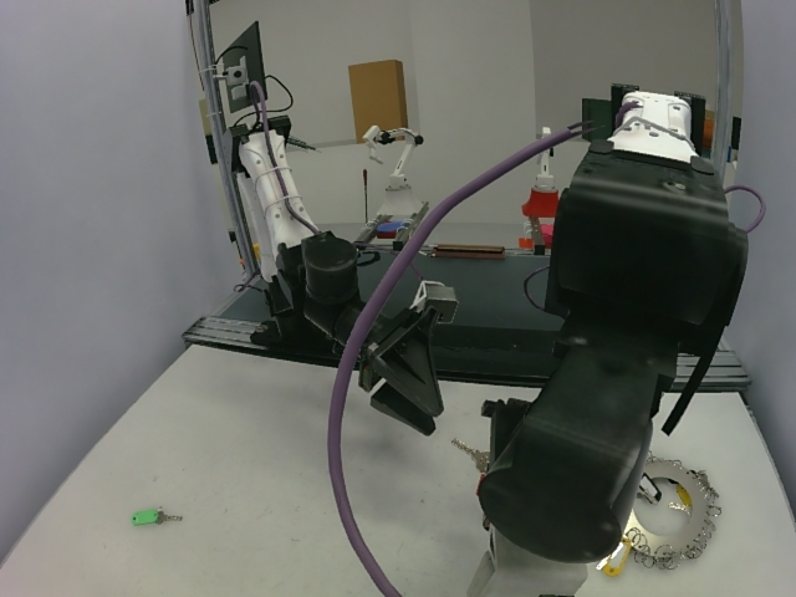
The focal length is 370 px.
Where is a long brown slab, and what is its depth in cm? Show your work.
Position in the image: (440, 249)
Opposite edges: (431, 250), (504, 253)
Apparent size = √((504 − 431)² + (253 − 250)²) = 73 px
True size ≈ 20.3 cm
Depth = focal length × true size ÷ apparent size = 370 × 20.3 ÷ 73 = 102.9 cm
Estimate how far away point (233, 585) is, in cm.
30.5
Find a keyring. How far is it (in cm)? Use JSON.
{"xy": [692, 493], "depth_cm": 31.8}
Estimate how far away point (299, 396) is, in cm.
58.7
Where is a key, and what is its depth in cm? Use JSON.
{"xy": [153, 519], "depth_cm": 36.6}
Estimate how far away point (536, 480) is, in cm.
10.0
